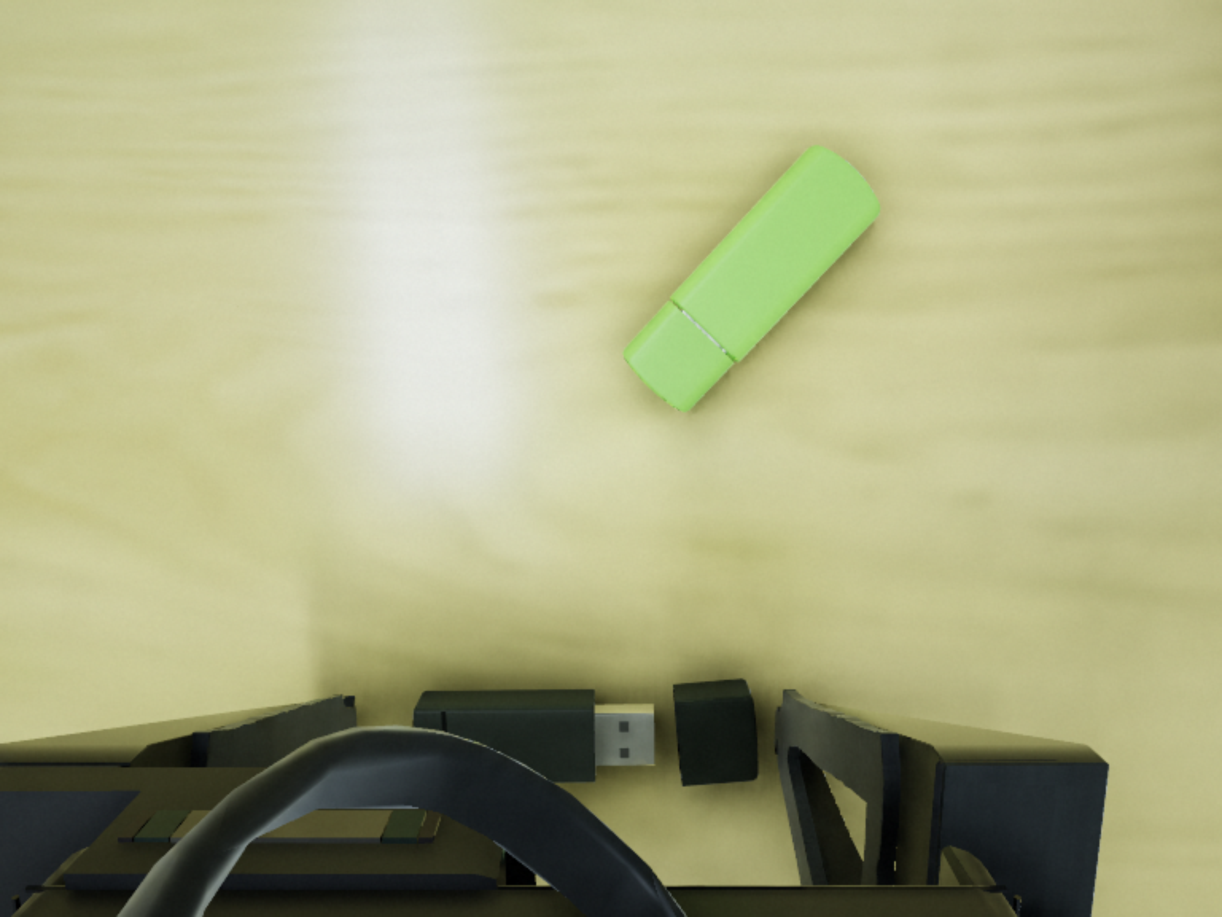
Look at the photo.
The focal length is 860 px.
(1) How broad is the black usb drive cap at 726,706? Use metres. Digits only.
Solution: 0.016
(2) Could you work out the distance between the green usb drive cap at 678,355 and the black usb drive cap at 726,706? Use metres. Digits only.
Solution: 0.072
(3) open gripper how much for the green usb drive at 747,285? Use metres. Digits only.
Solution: 0.018
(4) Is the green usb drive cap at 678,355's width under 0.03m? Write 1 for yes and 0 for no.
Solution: 1
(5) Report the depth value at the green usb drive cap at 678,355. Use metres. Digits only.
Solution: 0.166
